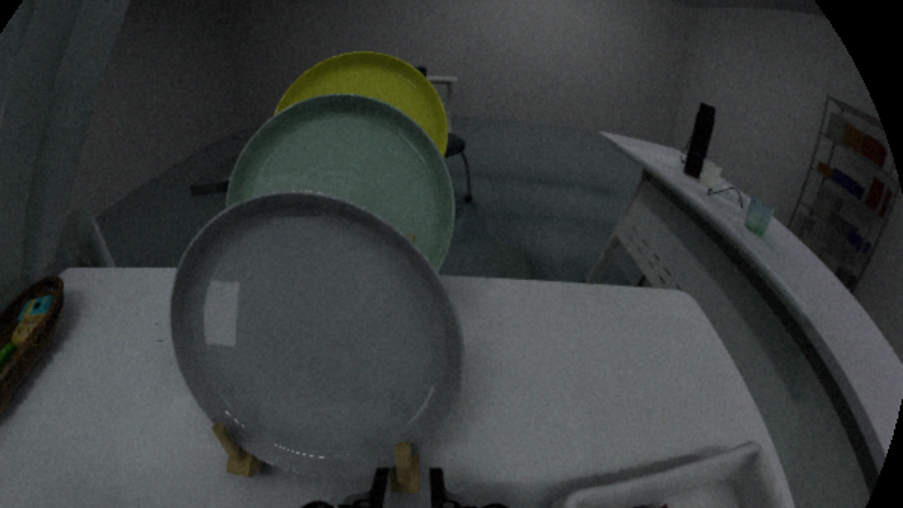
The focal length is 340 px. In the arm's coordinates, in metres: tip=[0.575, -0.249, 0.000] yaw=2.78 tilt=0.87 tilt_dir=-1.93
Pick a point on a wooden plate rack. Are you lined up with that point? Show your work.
Wooden plate rack: at (406, 473)
Spot straight below the gripper: (411, 506)
Gap right in the picture ≈ -0.003 m
Gap up in the picture ≈ 0.008 m
Picture right, in the arm's axes = (cos(yaw), sin(yaw)) = (cos(2.78), sin(2.78)) = (-0.935, 0.354)
Picture up, in the arm's axes = (-sin(yaw), cos(yaw)) = (-0.354, -0.935)
Move = gap right × picture right + gap up × picture up = -0.003 × (-0.935, 0.354) + 0.008 × (-0.354, -0.935) = (0.000, -0.009) m
Goal = tip + move = (0.575, -0.249) + (0.000, -0.009) = (0.575, -0.258) m
Length of the move = √(0.000² + (-0.009)²) = 0.009 m
Lined up (within 0.02 m)? 0.009 < 0.02, so yes
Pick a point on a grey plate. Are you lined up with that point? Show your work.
Grey plate: at (295, 368)
Spot straight below the gripper: (411, 506)
Gap right in the picture ≈ -0.069 m
Gap up in the picture ≈ 0.056 m
Picture right, in the arm's axes = (cos(yaw), sin(yaw)) = (cos(2.78), sin(2.78)) = (-0.935, 0.354)
Picture up, in the arm's axes = (-sin(yaw), cos(yaw)) = (-0.354, -0.935)
Move = gap right × picture right + gap up × picture up = -0.069 × (-0.935, 0.354) + 0.056 × (-0.354, -0.935) = (0.045, -0.077) m
Goal = tip + move = (0.575, -0.249) + (0.045, -0.077) = (0.620, -0.326) m
Length of the move = √(0.045² + (-0.077)²) = 0.089 m
Lined up (within 0.02 m)? 0.089 ≥ 0.02, so no
